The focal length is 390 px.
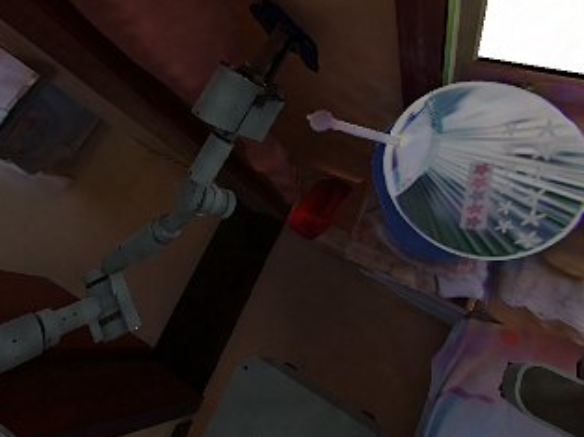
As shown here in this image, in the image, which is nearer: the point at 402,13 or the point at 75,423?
the point at 402,13

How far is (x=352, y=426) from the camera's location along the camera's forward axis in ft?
4.045

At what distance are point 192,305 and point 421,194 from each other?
58.13 inches

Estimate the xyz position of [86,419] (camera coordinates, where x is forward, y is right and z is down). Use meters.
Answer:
(1.176, -0.543, 0.499)

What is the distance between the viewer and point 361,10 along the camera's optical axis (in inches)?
20.40

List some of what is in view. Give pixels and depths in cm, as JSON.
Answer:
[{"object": "dark blue cloth", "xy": [278, 13], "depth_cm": 56.5}, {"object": "red pouch", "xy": [309, 209], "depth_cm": 123.3}, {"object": "hand fan", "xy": [456, 164], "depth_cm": 56.3}]

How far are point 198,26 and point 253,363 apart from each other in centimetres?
108.8

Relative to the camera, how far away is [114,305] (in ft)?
2.729

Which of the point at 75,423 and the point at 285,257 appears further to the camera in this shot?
the point at 285,257

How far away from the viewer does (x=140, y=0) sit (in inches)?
18.66

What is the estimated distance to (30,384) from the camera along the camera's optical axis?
1.190 meters

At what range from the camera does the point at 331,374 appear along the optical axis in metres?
1.612

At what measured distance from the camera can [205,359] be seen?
1.770 metres

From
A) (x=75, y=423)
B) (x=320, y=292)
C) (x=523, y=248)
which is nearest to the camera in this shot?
(x=523, y=248)

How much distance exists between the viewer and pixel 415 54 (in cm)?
54.6

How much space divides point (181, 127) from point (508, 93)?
0.746 m

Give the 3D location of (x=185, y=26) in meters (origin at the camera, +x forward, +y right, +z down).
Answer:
(0.532, -0.160, -0.292)

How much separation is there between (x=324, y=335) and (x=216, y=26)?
1336 mm
